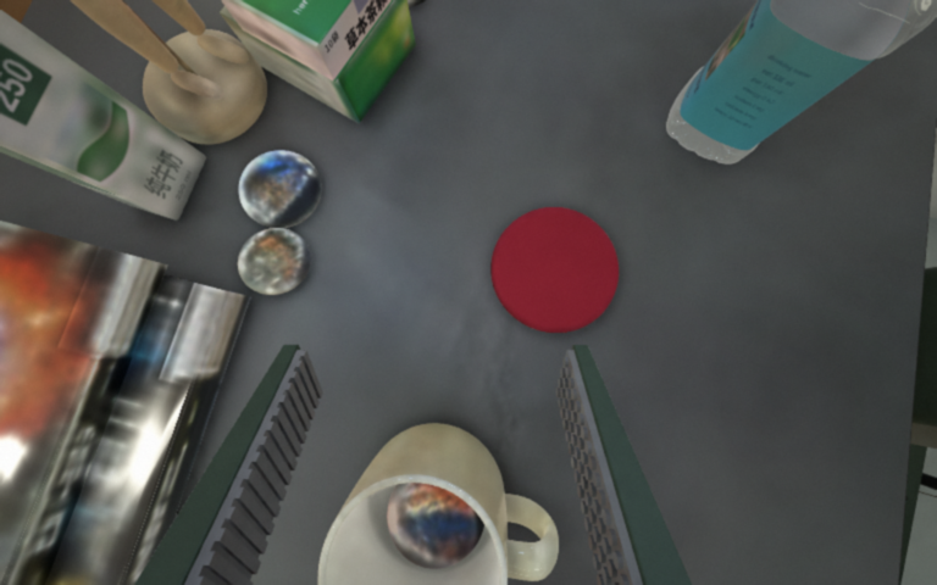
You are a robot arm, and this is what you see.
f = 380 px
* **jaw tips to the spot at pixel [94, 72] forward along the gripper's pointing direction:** 244 millimetres
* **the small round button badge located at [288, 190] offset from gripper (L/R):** left 118 millimetres
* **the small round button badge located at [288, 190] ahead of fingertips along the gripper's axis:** 162 millimetres
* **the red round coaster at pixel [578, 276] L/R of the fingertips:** right
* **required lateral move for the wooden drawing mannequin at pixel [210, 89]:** left
